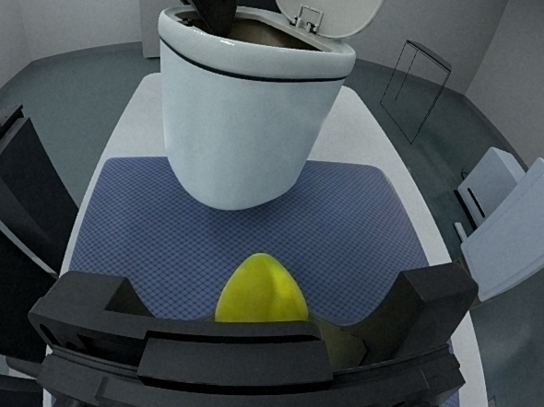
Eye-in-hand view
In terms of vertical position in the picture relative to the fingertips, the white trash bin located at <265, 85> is further up.
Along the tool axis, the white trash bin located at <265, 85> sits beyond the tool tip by 2.5 cm.
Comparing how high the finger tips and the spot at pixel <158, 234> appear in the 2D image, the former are lower.
